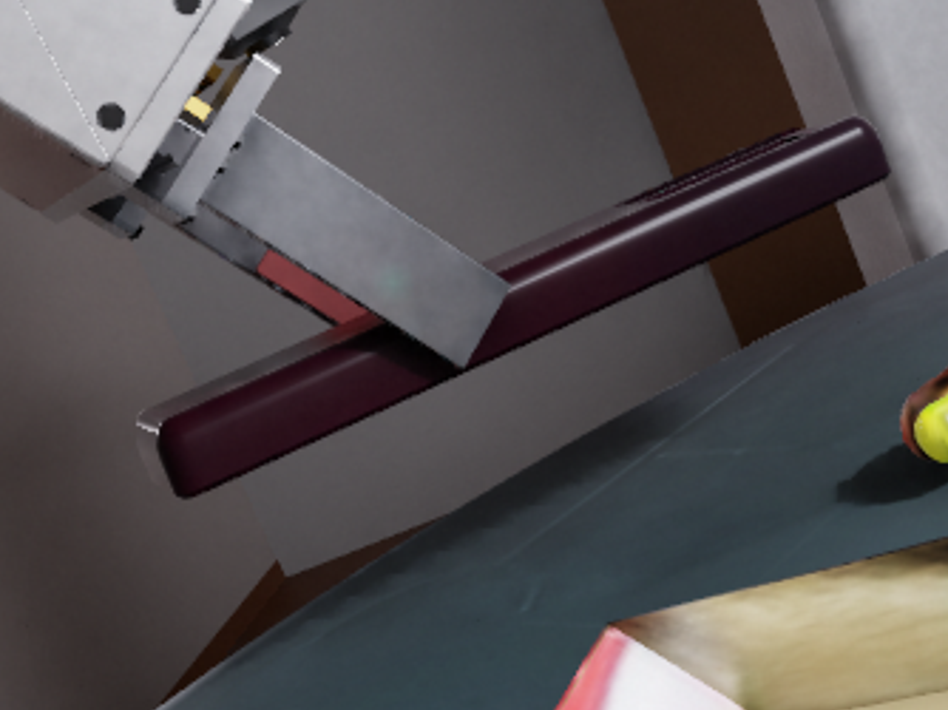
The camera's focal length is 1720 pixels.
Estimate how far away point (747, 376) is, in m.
0.53
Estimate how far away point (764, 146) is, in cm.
47.1
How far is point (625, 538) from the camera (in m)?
0.44
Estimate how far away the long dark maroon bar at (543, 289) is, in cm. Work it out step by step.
Physical size ≈ 19.8 cm
Edge pixels: (144, 464), (880, 142)
Size in pixels = √((880 - 144)² + (464 - 142)²) = 803 px
Depth = focal length × physical size / size in pixels = 1720 × 19.8 / 803 = 42.4 cm
